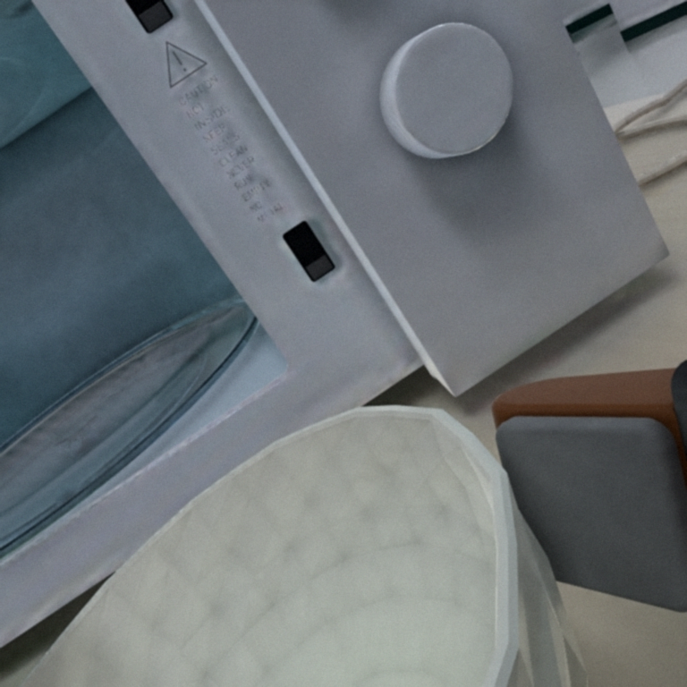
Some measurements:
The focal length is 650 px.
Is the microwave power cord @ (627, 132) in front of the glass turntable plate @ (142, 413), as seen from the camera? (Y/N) N.
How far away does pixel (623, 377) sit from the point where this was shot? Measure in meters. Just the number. 0.090
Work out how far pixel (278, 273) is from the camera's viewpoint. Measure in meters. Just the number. 0.251
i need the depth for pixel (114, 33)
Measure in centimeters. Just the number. 22.1
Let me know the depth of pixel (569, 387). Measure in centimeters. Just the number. 9.2
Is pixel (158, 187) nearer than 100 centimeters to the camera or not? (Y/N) Y.
